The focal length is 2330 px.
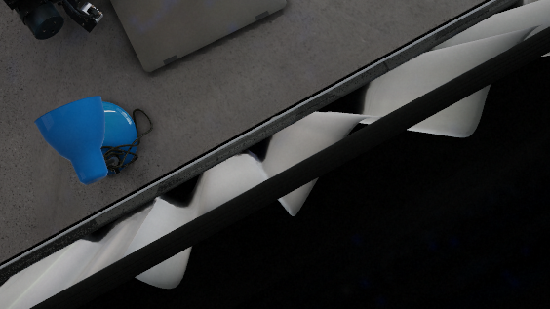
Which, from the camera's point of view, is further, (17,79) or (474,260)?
(17,79)

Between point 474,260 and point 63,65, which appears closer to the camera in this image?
point 474,260

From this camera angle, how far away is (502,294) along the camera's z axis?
314.8 centimetres

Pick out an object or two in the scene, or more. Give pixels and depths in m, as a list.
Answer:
- blue desk lamp (99, 129): 4.145 m

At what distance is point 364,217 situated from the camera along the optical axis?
209.83 inches

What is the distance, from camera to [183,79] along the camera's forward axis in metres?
4.513

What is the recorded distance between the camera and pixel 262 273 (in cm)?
532.7

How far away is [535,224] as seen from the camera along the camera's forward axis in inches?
143.63

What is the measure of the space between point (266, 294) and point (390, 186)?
0.406 meters

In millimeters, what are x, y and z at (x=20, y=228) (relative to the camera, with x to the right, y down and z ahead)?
(-491, 143, 4512)

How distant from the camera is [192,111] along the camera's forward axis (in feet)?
14.813

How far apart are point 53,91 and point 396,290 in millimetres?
962

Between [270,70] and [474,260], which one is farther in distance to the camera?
[270,70]

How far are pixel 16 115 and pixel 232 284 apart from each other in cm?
98.5

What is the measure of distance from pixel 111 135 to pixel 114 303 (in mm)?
917

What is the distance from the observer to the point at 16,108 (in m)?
4.507

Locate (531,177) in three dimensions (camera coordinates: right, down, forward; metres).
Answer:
(0.475, 0.043, 4.320)

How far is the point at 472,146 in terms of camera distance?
533.2cm
